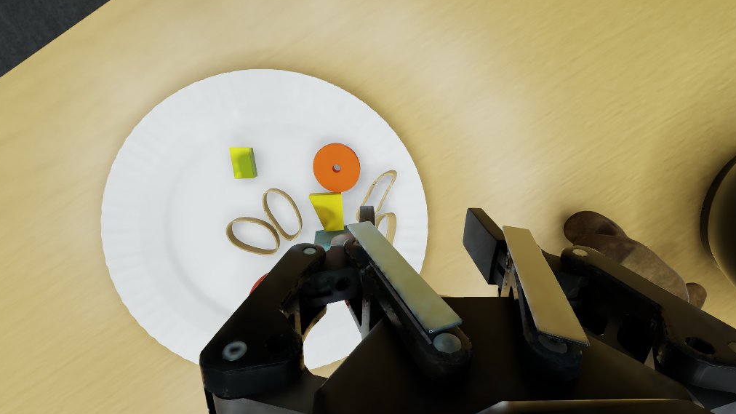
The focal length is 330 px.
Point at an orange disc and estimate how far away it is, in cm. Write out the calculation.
Pixel: (323, 170)
Edges: (336, 142), (336, 192)
Size in the image = 192 - 142 = 50 px
Real size ≈ 3.6 cm
Depth = focal length · real size / size in the image = 330 · 3.6 / 50 = 23.8 cm
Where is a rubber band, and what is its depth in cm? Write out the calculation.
Pixel: (268, 210)
Edges: (267, 189), (298, 235)
Size in the image = √((298 - 267)² + (235 - 189)²) = 55 px
Real size ≈ 4.0 cm
Depth = focal length · real size / size in the image = 330 · 4.0 / 55 = 24.0 cm
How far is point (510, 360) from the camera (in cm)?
7.8
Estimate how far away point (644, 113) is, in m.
0.267
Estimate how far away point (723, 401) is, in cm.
7.7
